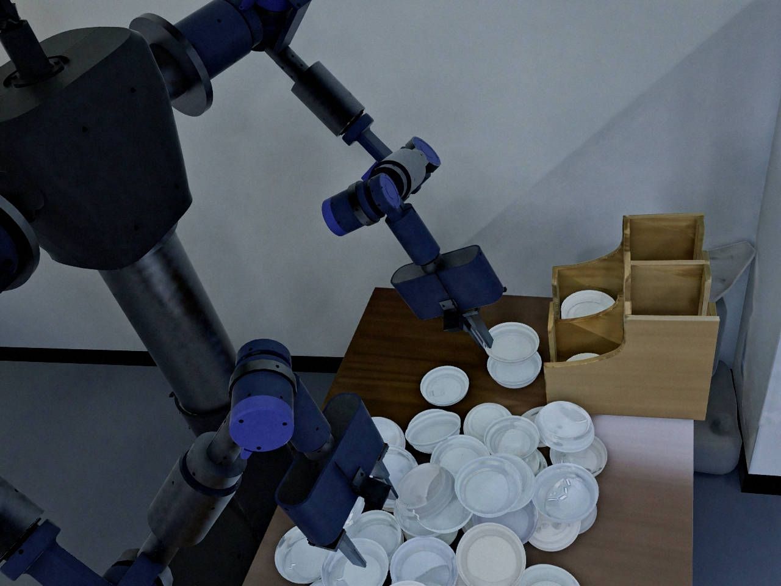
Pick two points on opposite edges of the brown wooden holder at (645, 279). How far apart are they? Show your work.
Physical size: about 31.0 cm
Edges: (627, 416), (638, 214)
Size in the image = sqrt((638 - 627)^2 + (416 - 214)^2) = 202 px
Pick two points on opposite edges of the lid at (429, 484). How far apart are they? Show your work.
Physical size: about 8.9 cm
Edges: (400, 514), (446, 468)
Size in the image = sqrt((446 - 400)^2 + (514 - 468)^2) = 65 px
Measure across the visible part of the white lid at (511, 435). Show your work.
Physical size: about 8.1 cm
Edges: (485, 431), (539, 441)
Size in the image = sqrt((539 - 485)^2 + (441 - 431)^2) = 55 px
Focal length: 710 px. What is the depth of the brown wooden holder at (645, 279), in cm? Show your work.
Distance from the camera = focal length * physical size / size in the image = 710 * 31.0 / 202 = 109.0 cm
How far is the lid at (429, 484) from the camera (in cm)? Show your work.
Distance from the camera = focal length * physical size / size in the image = 710 * 8.9 / 65 = 97.2 cm
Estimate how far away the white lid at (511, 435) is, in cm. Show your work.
Distance from the camera = focal length * physical size / size in the image = 710 * 8.1 / 55 = 104.6 cm
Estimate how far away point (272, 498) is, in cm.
155.1
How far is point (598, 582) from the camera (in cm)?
92.3
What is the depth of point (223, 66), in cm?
120.2
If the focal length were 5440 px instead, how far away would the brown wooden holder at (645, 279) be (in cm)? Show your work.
Distance from the camera = focal length * physical size / size in the image = 5440 * 31.0 / 202 = 834.9 cm
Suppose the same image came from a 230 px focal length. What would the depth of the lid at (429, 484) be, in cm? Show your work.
Distance from the camera = focal length * physical size / size in the image = 230 * 8.9 / 65 = 31.5 cm
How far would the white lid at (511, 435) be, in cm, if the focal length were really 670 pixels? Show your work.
Distance from the camera = focal length * physical size / size in the image = 670 * 8.1 / 55 = 98.7 cm
